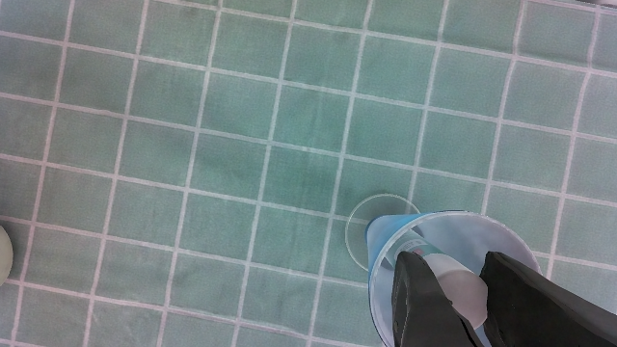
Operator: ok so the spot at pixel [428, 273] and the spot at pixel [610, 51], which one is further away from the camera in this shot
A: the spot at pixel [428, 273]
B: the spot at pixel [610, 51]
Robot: B
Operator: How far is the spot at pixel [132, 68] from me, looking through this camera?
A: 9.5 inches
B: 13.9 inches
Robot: A
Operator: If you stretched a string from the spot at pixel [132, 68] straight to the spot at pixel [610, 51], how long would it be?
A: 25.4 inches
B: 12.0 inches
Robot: B
